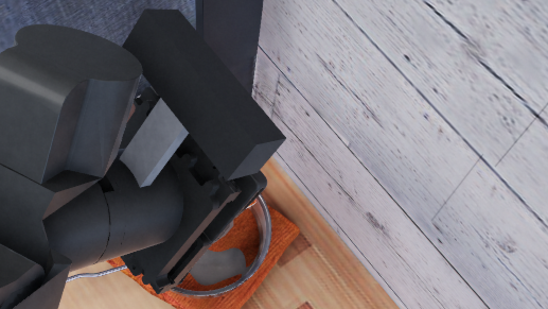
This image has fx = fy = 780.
**Question:** For this image, determine the depth of the silver metal pan located at (217, 268). In inches, please. Digits only.
**Answer:** 22.2

**Question:** Is pixel (88, 230) or pixel (307, 251) the nearer one?
**Answer:** pixel (88, 230)

**Question:** Distance to pixel (383, 245) exceeds distance to pixel (239, 172) by how much in inches? Digits only.
**Answer:** 6.4

**Question:** How do pixel (76, 19) and pixel (454, 236) compare, which is closer to the camera?
**Answer:** pixel (454, 236)

**Question:** Please report the distance between the lens and pixel (461, 167). In inches, please. Digits only.
**Answer:** 15.3

